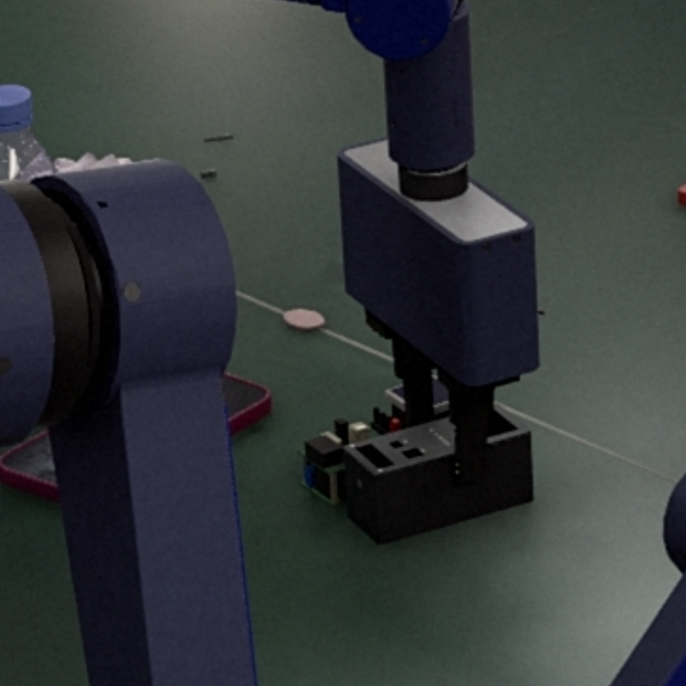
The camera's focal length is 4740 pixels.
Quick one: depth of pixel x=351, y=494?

2.59 meters

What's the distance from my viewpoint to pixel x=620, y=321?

2.80 meters

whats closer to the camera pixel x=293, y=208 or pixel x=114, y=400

pixel x=114, y=400

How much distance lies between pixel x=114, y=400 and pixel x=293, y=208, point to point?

1.39 meters

